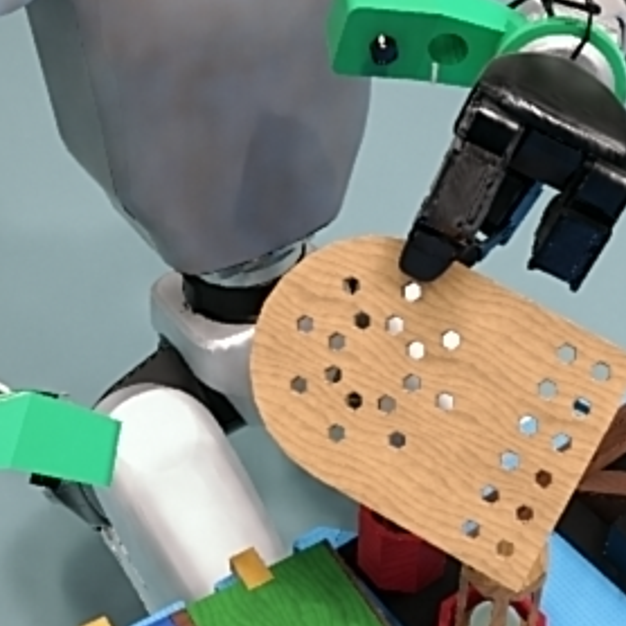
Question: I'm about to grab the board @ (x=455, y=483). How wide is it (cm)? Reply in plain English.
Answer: About 12.3 cm across.

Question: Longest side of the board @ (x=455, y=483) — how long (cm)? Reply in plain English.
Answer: It measures roughly 17.4 cm.

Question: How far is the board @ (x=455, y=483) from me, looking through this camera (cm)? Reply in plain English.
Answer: Depth: 61.2 cm.

